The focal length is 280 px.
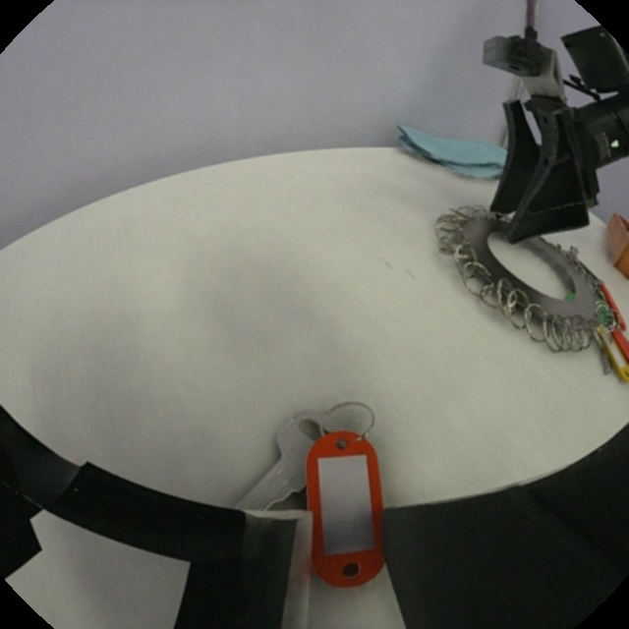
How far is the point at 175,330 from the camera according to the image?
0.115m

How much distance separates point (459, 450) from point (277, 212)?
18.3 centimetres

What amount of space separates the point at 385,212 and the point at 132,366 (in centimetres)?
20.0

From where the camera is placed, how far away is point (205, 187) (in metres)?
0.228

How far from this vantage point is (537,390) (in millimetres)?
103

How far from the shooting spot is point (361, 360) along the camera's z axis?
0.112m

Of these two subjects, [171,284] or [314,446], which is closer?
[314,446]

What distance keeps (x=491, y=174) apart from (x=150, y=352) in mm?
492

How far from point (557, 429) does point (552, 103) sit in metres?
0.211

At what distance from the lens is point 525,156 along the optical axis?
0.182 metres

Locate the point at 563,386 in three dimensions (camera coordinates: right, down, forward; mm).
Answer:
(131, 38, 104)

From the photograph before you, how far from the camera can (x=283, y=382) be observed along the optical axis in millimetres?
102

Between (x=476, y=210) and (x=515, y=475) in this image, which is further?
(x=476, y=210)

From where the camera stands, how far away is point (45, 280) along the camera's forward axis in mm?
132

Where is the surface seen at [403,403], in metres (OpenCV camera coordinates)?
(0.034, 0.034, 0.099)

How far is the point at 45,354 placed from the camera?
95mm

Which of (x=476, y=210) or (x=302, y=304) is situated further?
(x=476, y=210)
